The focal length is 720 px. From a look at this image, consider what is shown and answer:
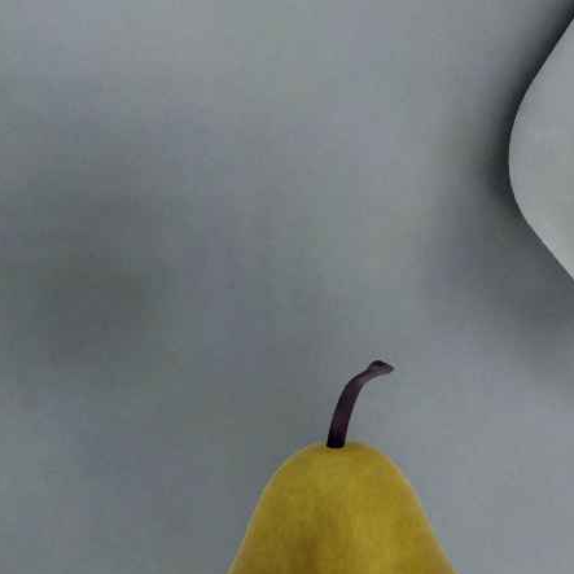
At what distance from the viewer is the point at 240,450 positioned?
24.0cm

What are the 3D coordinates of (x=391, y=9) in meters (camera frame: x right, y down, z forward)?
(0.028, -0.073, 0.183)

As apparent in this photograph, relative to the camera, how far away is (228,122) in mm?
191

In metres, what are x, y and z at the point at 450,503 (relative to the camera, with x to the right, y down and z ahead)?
(0.059, 0.077, 0.263)

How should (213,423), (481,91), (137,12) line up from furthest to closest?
(213,423), (481,91), (137,12)

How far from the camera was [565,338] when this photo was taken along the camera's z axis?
0.238 meters

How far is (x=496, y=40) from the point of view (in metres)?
0.191

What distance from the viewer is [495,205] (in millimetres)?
213

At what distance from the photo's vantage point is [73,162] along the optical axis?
0.191m

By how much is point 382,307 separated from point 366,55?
0.077 m

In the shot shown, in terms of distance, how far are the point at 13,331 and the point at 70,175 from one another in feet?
0.162

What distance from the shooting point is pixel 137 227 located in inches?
7.93

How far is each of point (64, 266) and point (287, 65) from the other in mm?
82

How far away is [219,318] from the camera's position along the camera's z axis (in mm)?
217

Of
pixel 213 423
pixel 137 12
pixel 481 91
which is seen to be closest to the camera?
pixel 137 12

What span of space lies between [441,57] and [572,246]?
66mm

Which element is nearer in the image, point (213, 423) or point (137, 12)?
point (137, 12)

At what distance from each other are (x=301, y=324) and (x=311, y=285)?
13 mm

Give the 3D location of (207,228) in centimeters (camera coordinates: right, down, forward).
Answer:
(-2.2, -1.7, 20.4)

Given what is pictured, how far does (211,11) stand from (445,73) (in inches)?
2.56

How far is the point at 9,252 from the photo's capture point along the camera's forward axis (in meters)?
0.200

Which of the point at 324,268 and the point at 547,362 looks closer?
the point at 324,268
